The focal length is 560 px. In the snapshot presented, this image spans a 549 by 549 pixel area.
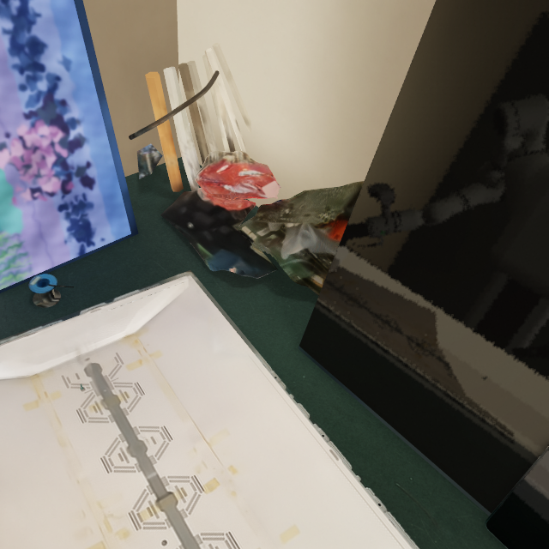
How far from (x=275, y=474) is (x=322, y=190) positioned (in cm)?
48.5

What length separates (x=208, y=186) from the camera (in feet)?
3.37

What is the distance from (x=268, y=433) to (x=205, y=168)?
0.53m

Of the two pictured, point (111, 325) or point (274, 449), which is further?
point (111, 325)

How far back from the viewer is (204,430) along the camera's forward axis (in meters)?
0.76

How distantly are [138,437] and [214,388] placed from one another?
0.12 meters

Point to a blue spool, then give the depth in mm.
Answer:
(43,289), 912 mm

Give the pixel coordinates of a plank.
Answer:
(161,129)

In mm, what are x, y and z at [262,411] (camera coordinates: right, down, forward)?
(-17, 186, 763)

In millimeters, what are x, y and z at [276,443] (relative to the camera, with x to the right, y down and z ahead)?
(3, 221, 732)

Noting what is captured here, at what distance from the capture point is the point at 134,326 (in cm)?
86.7

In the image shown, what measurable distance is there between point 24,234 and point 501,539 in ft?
2.76

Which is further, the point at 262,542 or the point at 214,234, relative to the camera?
the point at 214,234

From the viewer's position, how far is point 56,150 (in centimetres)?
92.3

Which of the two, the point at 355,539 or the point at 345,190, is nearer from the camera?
the point at 355,539

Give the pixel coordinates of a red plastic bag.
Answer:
[224, 172]

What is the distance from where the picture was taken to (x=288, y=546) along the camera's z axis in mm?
655

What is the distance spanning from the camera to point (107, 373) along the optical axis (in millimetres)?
814

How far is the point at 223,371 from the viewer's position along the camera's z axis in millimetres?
809

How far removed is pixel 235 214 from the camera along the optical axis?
3.513 feet
